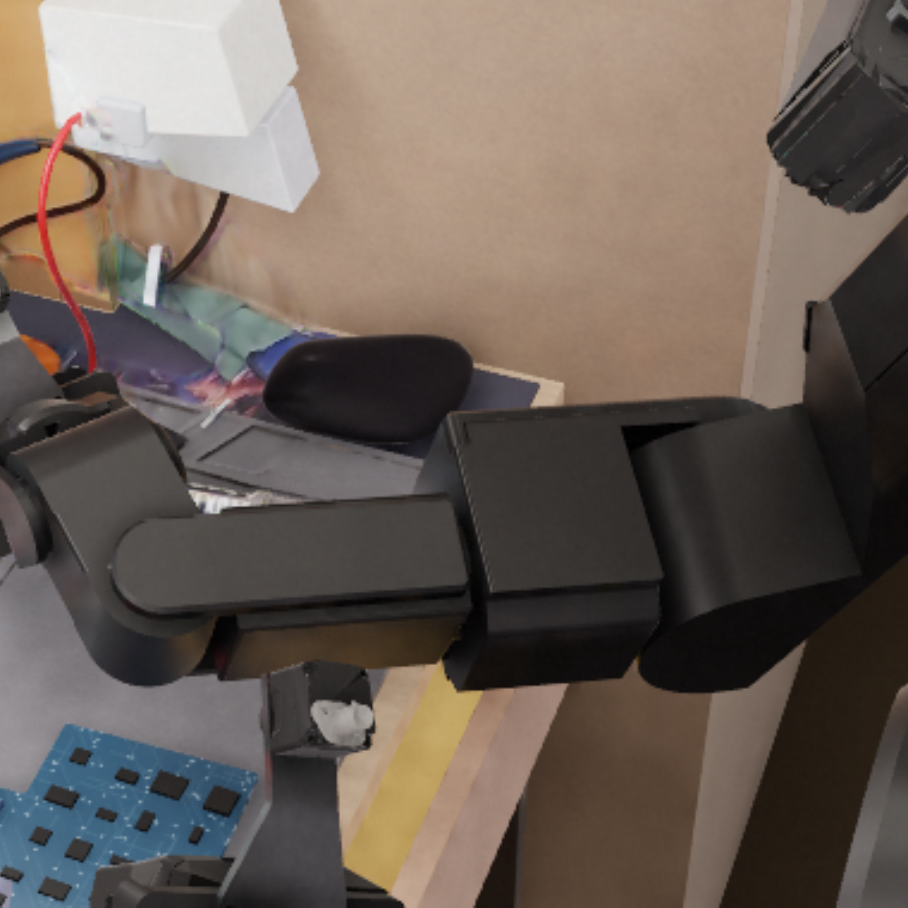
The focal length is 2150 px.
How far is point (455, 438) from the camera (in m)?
0.933
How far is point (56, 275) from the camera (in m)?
1.107
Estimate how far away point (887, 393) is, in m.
0.798
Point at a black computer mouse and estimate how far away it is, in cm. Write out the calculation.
Pixel: (316, 388)
Edge pixels: (263, 389), (468, 389)
Apparent size = 468 - 263 = 205 px
Actual size: about 11.4 cm
Depth = focal length * actual size / apparent size = 2150 * 11.4 / 205 = 119.6 cm
